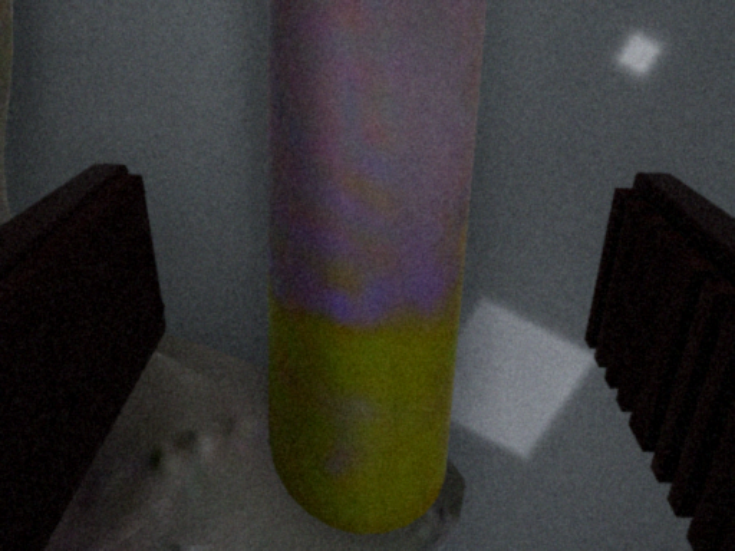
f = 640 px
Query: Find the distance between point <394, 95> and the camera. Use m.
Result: Roughly 0.080 metres from the viewpoint.
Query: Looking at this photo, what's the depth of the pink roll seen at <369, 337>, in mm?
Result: About 90 millimetres.
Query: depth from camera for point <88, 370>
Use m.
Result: It's about 0.059 metres away.
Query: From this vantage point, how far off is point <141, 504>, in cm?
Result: About 9.3 centimetres from the camera.
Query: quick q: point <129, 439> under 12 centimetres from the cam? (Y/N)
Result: Y.
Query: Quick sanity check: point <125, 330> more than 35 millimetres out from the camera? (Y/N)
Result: Y.
